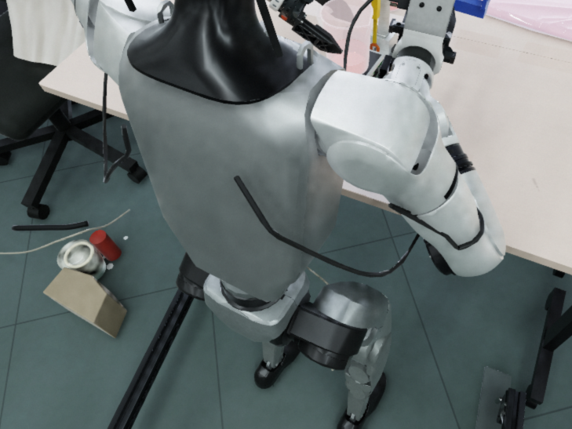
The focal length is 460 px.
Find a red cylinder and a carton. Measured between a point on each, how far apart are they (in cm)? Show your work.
Red cylinder: at (103, 242), depth ≈ 144.8 cm
Carton: at (85, 290), depth ≈ 132.1 cm
Offset in the image plane ≈ 12.6 cm
Depth offset = 144.8 - 132.1 = 12.7 cm
Distance = √(offset in the image plane² + depth offset²) = √(12.6² + 12.7²) = 17.9 cm
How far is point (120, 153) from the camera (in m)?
1.66
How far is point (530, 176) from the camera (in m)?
0.68
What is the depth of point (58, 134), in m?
1.68
